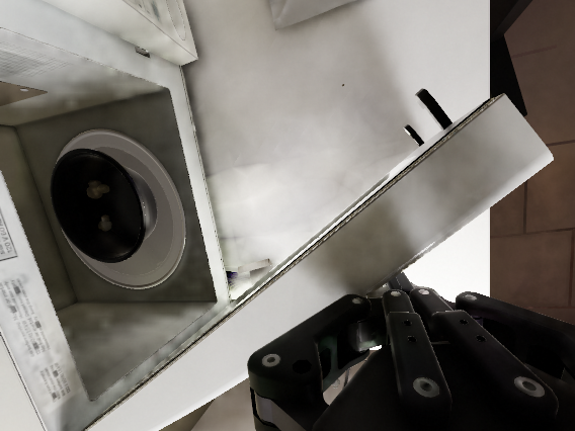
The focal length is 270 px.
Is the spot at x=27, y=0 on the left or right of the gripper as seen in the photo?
Left.

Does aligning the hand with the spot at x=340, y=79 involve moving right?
No.

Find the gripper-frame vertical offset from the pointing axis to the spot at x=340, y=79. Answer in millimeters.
Up 184 millimeters.

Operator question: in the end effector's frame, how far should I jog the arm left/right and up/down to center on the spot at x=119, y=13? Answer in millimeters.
Left 275 millimeters, then up 231 millimeters.

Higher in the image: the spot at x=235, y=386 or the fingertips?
The fingertips.

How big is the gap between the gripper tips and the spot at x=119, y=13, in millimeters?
415 millimeters.

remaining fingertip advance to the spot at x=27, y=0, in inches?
5.4 inches.

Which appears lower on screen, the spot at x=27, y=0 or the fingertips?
The fingertips.

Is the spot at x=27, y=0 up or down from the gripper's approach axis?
Up.

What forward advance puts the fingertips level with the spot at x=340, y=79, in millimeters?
287 millimeters.

